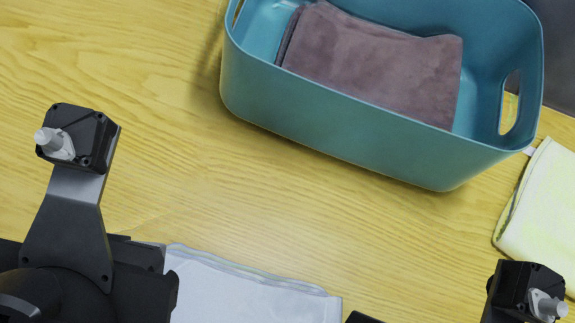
### Tell me the distance from the viewpoint to point (341, 54).
61.7 centimeters.

### How far do you reckon point (189, 213) is from point (127, 255)?
24.9 centimeters.

### Point (569, 271) — depth?
58.3 centimeters.

### What's the depth of point (189, 213) in this frame?
53.0 centimeters.

### Point (96, 71) nearer to the lens than point (127, 255)? Answer yes or no.
No.

### How far into the scene is point (104, 14), counting from the camera?
60.4 centimeters.

### Let me know the depth of point (259, 171).
56.7 centimeters.

